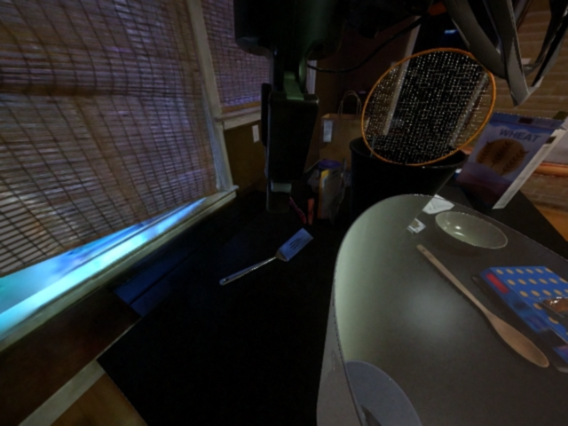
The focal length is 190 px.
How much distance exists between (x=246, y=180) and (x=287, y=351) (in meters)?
1.302

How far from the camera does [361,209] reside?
0.564m

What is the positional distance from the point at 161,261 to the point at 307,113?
1.075 m

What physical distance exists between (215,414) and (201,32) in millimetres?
1336

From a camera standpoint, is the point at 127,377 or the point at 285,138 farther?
the point at 127,377

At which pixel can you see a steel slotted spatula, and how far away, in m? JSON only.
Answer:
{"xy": [285, 248], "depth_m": 0.569}

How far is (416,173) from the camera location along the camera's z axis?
1.364 ft

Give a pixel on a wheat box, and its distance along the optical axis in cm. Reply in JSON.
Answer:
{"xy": [500, 158], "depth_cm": 70.6}

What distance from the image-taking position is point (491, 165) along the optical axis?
0.733 m

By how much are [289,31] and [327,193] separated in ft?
1.788

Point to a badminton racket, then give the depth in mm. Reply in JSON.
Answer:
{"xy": [488, 114], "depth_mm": 445}

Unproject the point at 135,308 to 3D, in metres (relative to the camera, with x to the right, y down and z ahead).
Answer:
(-0.587, 0.377, 0.742)

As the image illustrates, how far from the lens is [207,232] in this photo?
110.5cm

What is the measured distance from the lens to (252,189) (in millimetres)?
1620

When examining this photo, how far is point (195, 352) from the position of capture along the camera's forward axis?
36.4 cm

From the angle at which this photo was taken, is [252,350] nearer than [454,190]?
Yes

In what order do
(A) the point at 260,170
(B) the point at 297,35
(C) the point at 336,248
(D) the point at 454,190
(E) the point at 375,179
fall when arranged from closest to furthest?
(B) the point at 297,35 → (E) the point at 375,179 → (C) the point at 336,248 → (D) the point at 454,190 → (A) the point at 260,170

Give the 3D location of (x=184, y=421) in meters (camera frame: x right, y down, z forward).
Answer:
(-0.155, 0.323, 0.291)

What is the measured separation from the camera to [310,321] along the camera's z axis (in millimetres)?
408

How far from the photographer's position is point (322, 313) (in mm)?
421
